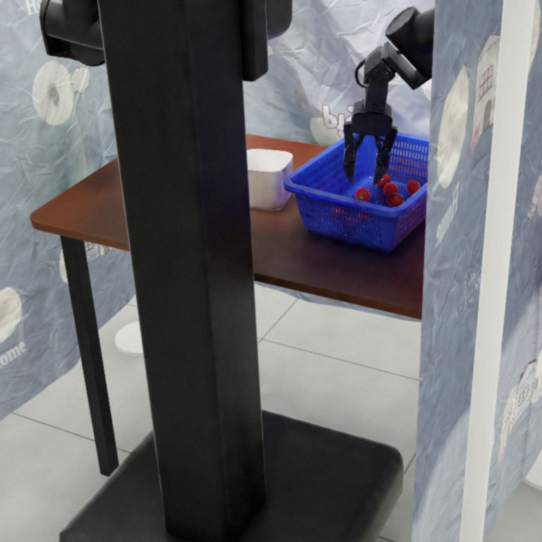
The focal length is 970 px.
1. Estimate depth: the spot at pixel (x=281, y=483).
About 2.08 metres
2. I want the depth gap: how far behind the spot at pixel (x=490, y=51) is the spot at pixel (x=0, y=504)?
About 1.18 metres
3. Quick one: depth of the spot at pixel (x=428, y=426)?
About 1.23 metres
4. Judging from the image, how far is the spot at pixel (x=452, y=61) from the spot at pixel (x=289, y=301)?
About 2.14 metres
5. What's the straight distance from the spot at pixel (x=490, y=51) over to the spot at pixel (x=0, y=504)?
About 1.72 metres
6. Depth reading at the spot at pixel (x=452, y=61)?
About 1.01 metres
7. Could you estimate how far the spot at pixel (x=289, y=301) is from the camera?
About 3.12 metres
